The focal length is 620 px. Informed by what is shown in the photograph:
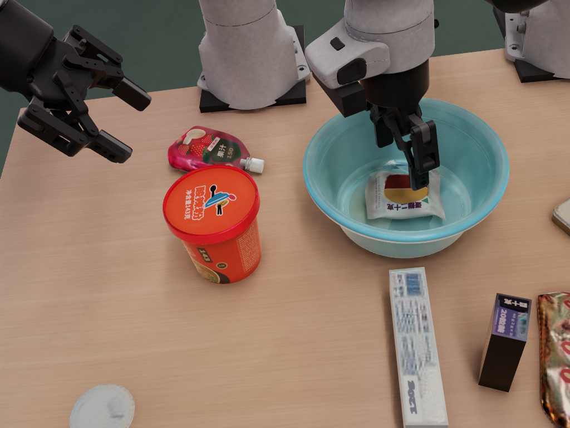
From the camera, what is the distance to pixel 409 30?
1.929 feet

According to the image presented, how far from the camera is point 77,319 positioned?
0.762 meters

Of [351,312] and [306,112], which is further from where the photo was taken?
[306,112]

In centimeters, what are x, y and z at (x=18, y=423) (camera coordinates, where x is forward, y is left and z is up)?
(68.1, 29.5, -23.1)

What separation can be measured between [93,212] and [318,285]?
35.0cm

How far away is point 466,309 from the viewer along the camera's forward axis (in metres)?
0.705

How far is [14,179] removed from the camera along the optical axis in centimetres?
94.4

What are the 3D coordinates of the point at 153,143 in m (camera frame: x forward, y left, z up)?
(0.959, 0.204, 0.110)

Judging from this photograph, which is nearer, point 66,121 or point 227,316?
point 66,121

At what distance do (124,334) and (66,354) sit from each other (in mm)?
71

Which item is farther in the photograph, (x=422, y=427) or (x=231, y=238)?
(x=231, y=238)

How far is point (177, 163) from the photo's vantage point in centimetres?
89.2

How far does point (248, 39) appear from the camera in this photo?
0.894 metres

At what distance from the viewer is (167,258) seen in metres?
0.807

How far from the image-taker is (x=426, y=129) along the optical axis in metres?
0.645

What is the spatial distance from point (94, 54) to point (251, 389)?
39.5cm

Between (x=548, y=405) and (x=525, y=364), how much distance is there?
5.2cm

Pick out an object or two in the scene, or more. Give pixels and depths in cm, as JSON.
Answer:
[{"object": "white snack packet", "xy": [396, 193], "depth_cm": 80.0}]
